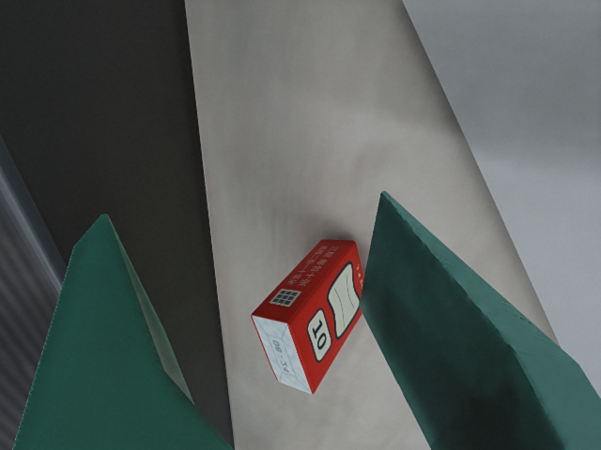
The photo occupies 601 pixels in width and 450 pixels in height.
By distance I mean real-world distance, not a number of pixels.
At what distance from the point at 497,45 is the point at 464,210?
7.3cm

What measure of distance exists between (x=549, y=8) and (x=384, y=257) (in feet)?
0.340

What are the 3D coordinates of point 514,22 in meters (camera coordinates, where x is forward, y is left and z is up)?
(0.110, -0.072, 0.069)

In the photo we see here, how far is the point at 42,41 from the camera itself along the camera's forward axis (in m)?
0.138

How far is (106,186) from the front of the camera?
188 millimetres

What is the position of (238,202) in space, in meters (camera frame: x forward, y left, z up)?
(0.248, 0.047, 0.017)

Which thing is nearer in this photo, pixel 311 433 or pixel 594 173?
pixel 594 173

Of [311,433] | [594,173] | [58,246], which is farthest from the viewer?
[311,433]

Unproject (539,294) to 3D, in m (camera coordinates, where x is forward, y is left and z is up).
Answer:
(0.151, -0.112, -0.033)

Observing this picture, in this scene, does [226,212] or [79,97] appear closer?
[79,97]

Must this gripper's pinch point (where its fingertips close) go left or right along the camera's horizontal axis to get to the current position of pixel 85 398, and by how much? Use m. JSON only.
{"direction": "left", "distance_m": 0.027}

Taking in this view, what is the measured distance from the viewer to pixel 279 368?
0.177 meters

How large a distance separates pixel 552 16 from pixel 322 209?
0.445ft

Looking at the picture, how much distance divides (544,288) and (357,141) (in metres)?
0.112

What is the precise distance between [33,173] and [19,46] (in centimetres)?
5.5

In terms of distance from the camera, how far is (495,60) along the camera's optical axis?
117mm

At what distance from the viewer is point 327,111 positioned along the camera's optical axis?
0.172 m

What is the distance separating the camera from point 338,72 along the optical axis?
159mm

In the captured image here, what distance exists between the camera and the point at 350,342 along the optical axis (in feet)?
0.854

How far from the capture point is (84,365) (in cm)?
3.9

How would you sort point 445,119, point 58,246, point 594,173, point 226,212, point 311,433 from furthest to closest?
point 311,433, point 226,212, point 58,246, point 445,119, point 594,173

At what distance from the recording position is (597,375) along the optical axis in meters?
0.155

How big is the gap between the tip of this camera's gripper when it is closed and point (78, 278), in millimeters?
52

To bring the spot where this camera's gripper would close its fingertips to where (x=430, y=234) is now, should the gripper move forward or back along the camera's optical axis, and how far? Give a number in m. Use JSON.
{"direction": "back", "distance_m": 0.028}

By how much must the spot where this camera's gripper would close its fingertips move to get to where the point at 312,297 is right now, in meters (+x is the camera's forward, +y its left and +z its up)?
(0.083, -0.003, -0.031)

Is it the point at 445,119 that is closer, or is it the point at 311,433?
the point at 445,119

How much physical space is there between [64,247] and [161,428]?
18.8cm
